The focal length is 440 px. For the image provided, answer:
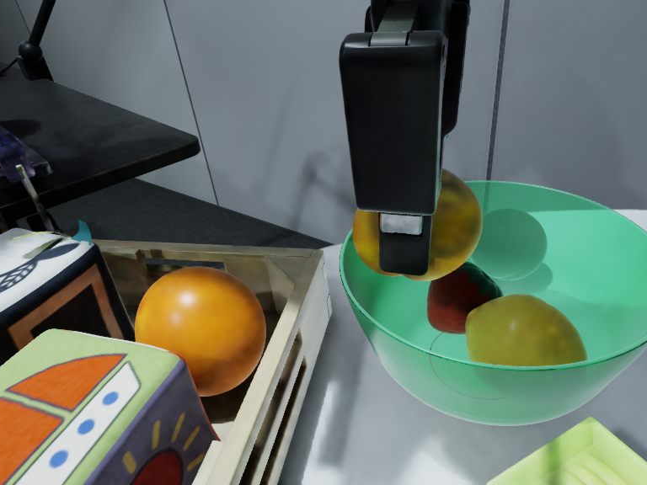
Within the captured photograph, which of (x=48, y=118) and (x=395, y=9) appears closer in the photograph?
(x=395, y=9)

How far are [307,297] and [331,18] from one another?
1.183m

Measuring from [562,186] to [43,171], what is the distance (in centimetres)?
106.5

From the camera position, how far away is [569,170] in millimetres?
1042

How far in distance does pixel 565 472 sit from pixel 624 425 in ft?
0.307

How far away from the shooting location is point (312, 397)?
25.7 cm

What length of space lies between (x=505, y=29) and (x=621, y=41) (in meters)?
0.233

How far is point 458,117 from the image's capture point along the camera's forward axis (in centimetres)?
114.9

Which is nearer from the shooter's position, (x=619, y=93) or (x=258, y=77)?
(x=619, y=93)

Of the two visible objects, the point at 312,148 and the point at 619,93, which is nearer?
the point at 619,93

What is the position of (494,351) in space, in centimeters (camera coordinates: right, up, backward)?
(8.3, -5.3, -21.4)

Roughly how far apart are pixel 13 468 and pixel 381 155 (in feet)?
0.505

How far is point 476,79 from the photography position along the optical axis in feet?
3.524

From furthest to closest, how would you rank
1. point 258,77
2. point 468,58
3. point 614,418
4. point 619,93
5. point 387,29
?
point 258,77, point 468,58, point 619,93, point 614,418, point 387,29

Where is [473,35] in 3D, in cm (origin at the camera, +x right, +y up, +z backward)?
(35.3, 48.4, -102.9)

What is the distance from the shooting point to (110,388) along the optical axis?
0.554 ft

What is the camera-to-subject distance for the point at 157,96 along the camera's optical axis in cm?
193.7

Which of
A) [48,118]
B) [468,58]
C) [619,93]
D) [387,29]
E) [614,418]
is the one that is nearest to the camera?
[387,29]

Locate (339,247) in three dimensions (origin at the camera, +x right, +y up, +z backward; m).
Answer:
(0.015, -0.004, -0.384)

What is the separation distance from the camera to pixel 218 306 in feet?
0.747

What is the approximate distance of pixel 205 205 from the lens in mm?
2096

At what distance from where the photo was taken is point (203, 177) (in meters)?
2.025

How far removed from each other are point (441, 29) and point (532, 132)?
1.047 m
